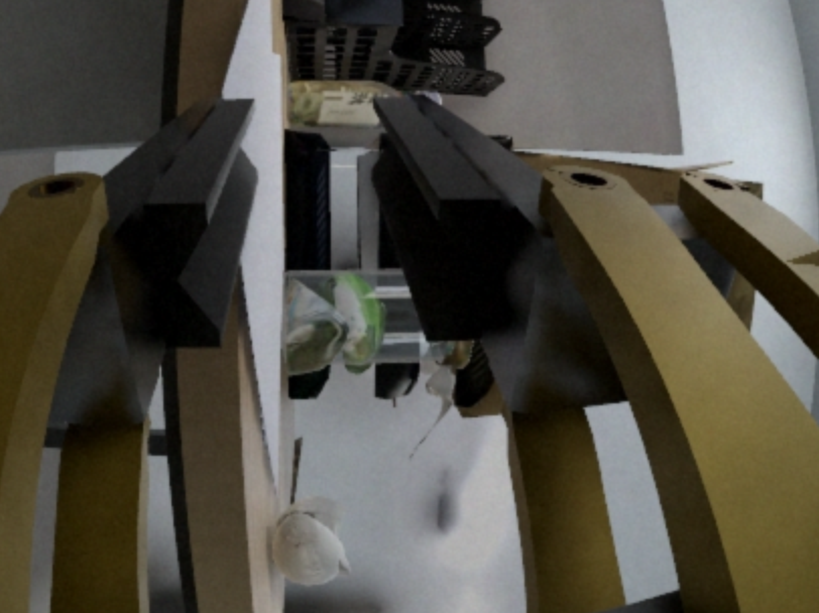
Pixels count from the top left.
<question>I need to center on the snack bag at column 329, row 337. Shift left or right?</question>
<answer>Right</answer>
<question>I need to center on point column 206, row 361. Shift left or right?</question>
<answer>Left</answer>
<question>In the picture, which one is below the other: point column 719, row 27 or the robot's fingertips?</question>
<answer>The robot's fingertips</answer>
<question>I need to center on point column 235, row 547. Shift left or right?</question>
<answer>Left</answer>
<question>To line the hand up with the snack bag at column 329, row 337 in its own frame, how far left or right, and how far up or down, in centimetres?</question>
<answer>Right 1.5 cm; down 27.7 cm</answer>
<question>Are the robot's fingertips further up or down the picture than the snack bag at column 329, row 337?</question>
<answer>Up</answer>
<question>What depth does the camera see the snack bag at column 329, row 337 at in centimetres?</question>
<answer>54.2 cm</answer>
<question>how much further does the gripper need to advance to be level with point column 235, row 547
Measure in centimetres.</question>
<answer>1.6 cm</answer>
